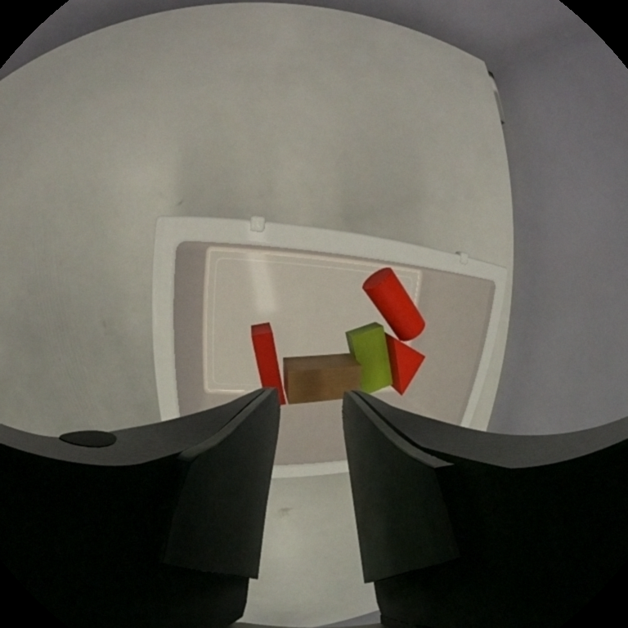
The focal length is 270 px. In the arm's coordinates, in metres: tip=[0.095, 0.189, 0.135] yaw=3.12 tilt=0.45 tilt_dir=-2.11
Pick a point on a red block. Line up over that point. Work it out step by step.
Red block: pixel (266, 374)
Going straight down, the gripper lands at: (281, 322)
Gap right in the picture ~ -0.012 m
Gap up in the picture ~ -0.026 m
Picture right, in the arm's axes = (cos(yaw), sin(yaw)) = (cos(3.12), sin(3.12)) = (-1.000, 0.022)
Picture up, in the arm's axes = (-sin(yaw), cos(yaw)) = (-0.022, -1.000)
Move = gap right * picture right + gap up * picture up = -0.012 * (-1.000, 0.022) + (-0.026) * (-0.022, -1.000) = (0.013, 0.026) m
Goal = tip + move = (0.095, 0.189) + (0.013, 0.026) = (0.108, 0.215) m
Length of the move = sqrt(0.013**2 + 0.026**2) = 0.029 m
Lined up before the move (within 0.02 m)? 0.029 >= 0.02, so no
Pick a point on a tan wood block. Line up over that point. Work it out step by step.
Tan wood block: pixel (302, 377)
Going straight down, the gripper lands at: (281, 322)
Gap right in the picture ~ 0.010 m
Gap up in the picture ~ -0.030 m
Picture right, in the arm's axes = (cos(yaw), sin(yaw)) = (cos(3.12), sin(3.12)) = (-1.000, 0.022)
Picture up, in the arm's axes = (-sin(yaw), cos(yaw)) = (-0.022, -1.000)
Move = gap right * picture right + gap up * picture up = 0.010 * (-1.000, 0.022) + (-0.030) * (-0.022, -1.000) = (-0.009, 0.030) m
Goal = tip + move = (0.095, 0.189) + (-0.009, 0.030) = (0.086, 0.219) m
Length of the move = sqrt((-0.009)**2 + 0.030**2) = 0.031 m
Lined up before the move (within 0.02 m)? 0.031 >= 0.02, so no
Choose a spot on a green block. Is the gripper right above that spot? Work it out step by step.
Green block: pixel (376, 362)
Going straight down, the gripper lands at: (281, 322)
Gap right in the picture ~ 0.068 m
Gap up in the picture ~ -0.031 m
Picture right, in the arm's axes = (cos(yaw), sin(yaw)) = (cos(3.12), sin(3.12)) = (-1.000, 0.022)
Picture up, in the arm's axes = (-sin(yaw), cos(yaw)) = (-0.022, -1.000)
Move = gap right * picture right + gap up * picture up = 0.068 * (-1.000, 0.022) + (-0.031) * (-0.022, -1.000) = (-0.067, 0.032) m
Goal = tip + move = (0.095, 0.189) + (-0.067, 0.032) = (0.028, 0.221) m
Length of the move = sqrt((-0.067)**2 + 0.032**2) = 0.074 m
Lined up (within 0.02 m)? 0.074 >= 0.02, so no
